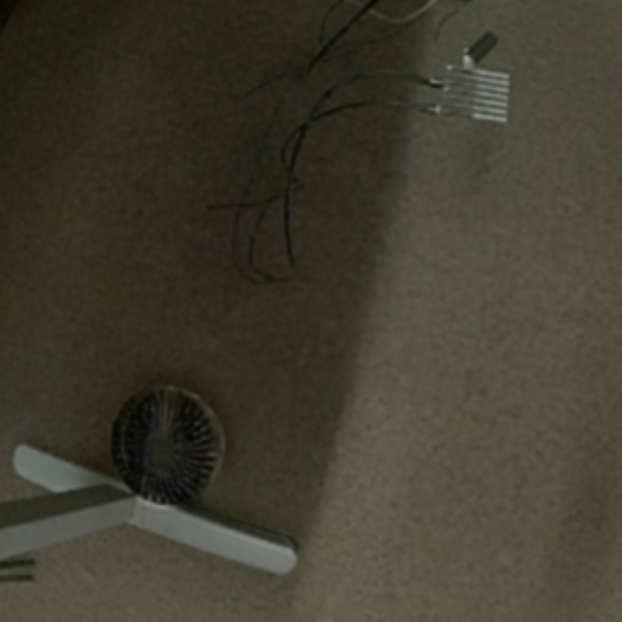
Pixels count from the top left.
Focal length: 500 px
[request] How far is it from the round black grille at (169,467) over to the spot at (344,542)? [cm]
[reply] Roughly 32.0 cm.
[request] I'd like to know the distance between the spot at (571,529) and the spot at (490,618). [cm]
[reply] Straight line: 20.2 cm.
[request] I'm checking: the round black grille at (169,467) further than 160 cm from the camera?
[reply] No.
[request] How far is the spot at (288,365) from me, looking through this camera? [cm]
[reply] The depth is 85.7 cm.
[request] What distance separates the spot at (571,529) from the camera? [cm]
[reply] Depth: 68.7 cm.
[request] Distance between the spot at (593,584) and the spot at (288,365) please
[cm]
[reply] ~65.4 cm
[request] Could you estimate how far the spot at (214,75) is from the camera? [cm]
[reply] Roughly 102.3 cm from the viewpoint.
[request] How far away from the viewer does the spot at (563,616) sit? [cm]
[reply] Estimated at 65.6 cm.
